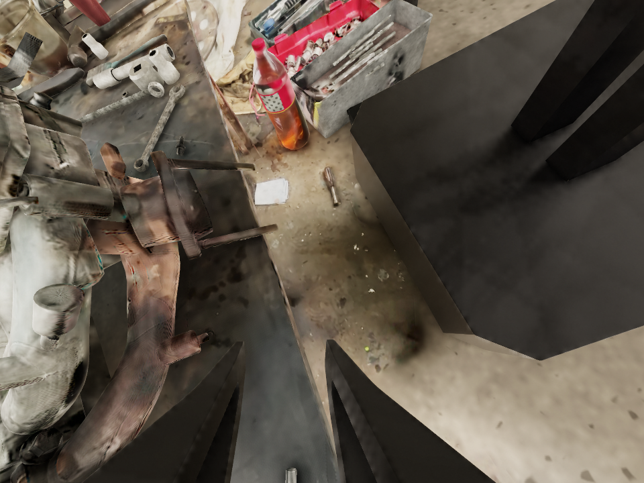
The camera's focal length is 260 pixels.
### Give me the direct distance from the folded white paper at pixel 272,192 to the cola bottle at pixel 282,103.
The actual distance between the folded white paper at pixel 272,192 and the cola bottle at pixel 282,103 is close to 10.8 inches.

### Which is closer: the silver wrench at pixel 147,150, the cola bottle at pixel 282,103?
When the silver wrench at pixel 147,150 and the cola bottle at pixel 282,103 are compared by distance to the camera, the closer is the silver wrench.

### For the folded white paper at pixel 272,192 and the spot at 104,412, whose distance to the camera is larger?
Of the folded white paper at pixel 272,192 and the spot at 104,412, the camera is farther from the folded white paper at pixel 272,192.

### The spot at 530,129 to the spot at 111,461, how far?
The distance from the spot at 530,129 to the spot at 111,461 is 26.2 inches.

